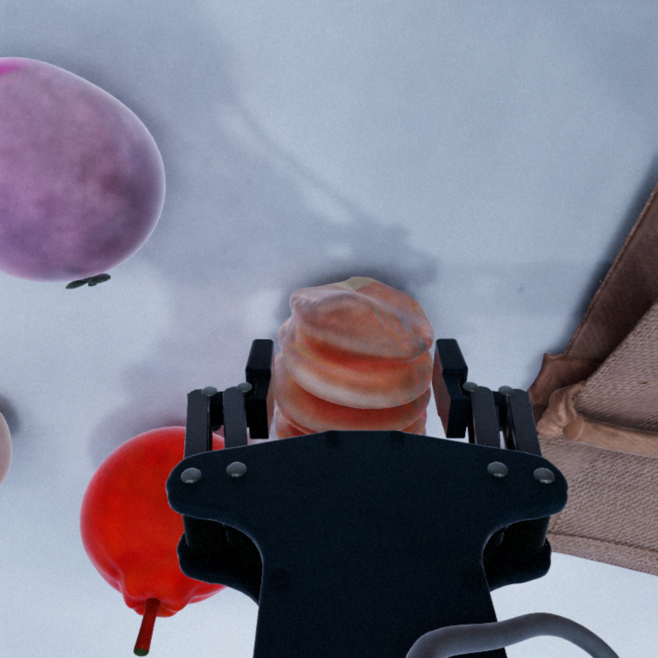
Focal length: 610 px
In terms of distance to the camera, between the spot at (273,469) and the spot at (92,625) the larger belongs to the spot at (92,625).
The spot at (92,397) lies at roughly 287 mm from the camera.
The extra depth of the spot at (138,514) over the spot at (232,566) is 104 mm.
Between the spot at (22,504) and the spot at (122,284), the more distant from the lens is the spot at (22,504).
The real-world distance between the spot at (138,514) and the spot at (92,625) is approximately 231 mm.
